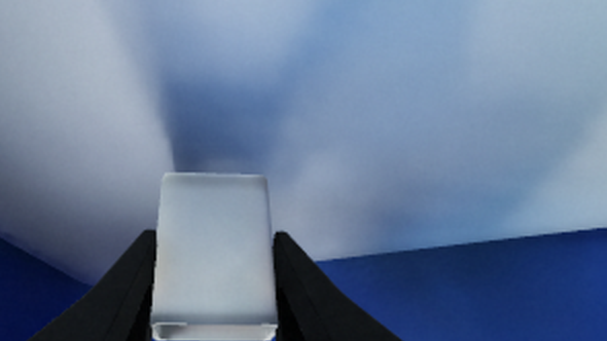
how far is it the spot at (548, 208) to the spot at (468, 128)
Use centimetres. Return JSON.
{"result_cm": 7.9}

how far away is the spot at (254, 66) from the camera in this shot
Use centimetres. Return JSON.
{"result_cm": 10.2}

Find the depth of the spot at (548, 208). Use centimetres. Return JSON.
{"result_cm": 19.2}

